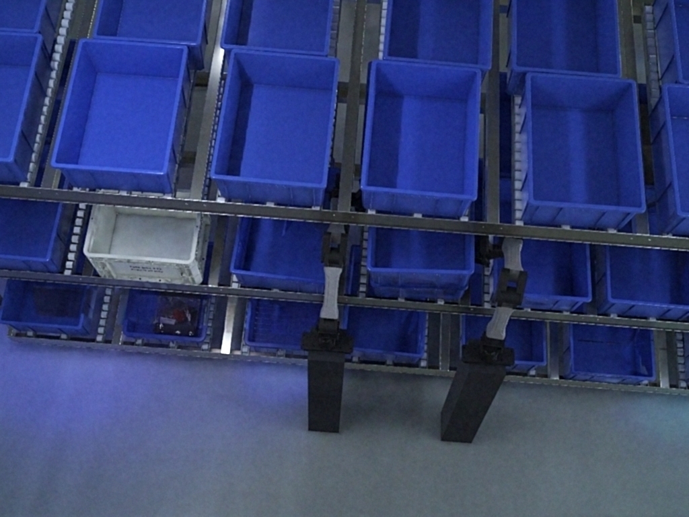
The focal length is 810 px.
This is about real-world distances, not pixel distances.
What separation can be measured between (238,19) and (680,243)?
1.74m

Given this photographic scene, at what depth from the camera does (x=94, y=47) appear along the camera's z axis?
276.1 cm

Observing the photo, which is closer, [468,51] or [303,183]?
[303,183]

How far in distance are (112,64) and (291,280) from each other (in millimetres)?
996

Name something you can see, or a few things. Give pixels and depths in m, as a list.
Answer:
- blue bin (440, 290): 3.093 m

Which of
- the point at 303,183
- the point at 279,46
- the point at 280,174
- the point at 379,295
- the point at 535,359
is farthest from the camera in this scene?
the point at 535,359

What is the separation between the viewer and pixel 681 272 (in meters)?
3.24

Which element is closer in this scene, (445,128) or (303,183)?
(303,183)

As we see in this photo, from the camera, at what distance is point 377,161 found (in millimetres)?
2779

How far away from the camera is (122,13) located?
117.68 inches

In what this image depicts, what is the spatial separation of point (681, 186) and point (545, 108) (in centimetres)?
53.3

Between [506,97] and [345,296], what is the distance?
1.16 m

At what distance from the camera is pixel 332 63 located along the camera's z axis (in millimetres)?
2743

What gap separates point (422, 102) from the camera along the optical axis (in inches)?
113.11

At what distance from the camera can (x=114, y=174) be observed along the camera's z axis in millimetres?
2576

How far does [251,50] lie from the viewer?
8.991 ft

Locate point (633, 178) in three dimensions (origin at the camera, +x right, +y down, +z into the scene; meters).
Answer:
(0.937, -0.259, 2.635)

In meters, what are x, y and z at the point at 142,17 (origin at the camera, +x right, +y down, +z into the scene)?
(-0.743, -0.883, 2.984)
